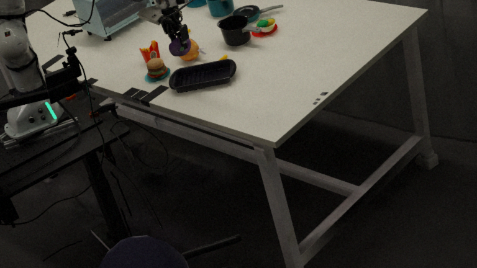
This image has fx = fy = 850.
- how far away is the black saucepan from the camera in this shot
A: 11.0 feet
B: 5.7 feet
- A
